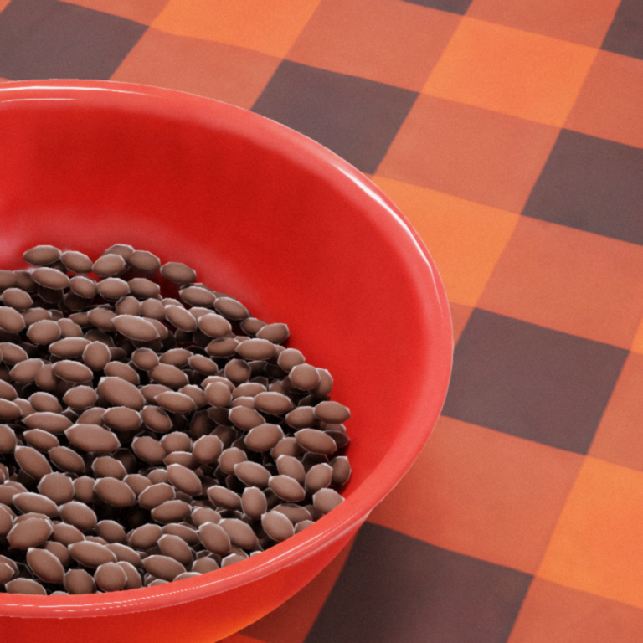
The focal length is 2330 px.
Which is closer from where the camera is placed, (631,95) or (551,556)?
(551,556)

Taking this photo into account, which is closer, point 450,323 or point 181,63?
point 450,323

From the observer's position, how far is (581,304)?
0.58m

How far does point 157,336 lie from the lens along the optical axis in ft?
1.76

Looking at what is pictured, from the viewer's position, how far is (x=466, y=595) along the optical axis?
0.51 m

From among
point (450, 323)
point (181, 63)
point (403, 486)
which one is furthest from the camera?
point (181, 63)

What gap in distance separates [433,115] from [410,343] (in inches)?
5.94

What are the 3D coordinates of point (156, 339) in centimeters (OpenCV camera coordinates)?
(-3.8, 0.4, 53.9)

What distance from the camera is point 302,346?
0.54 meters

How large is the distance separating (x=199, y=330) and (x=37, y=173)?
5.4 centimetres

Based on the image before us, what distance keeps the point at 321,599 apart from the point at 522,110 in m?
0.19

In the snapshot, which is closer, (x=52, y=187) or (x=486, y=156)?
(x=52, y=187)

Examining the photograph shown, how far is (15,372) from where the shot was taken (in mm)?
530

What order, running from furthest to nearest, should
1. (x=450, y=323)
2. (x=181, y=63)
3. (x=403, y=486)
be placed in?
(x=181, y=63), (x=403, y=486), (x=450, y=323)

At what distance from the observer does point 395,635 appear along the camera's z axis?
50.0cm

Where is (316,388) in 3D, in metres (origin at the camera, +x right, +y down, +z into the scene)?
(-0.001, 0.015, 0.520)

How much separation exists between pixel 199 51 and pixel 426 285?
176mm

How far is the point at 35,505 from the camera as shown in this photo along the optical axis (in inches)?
19.43

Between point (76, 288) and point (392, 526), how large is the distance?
0.305 feet

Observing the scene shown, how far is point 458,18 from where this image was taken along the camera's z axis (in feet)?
2.21

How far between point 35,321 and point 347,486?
8.8cm

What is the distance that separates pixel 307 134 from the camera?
62.8cm

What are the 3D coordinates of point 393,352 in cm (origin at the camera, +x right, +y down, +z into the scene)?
(1.6, 0.7, 51.0)
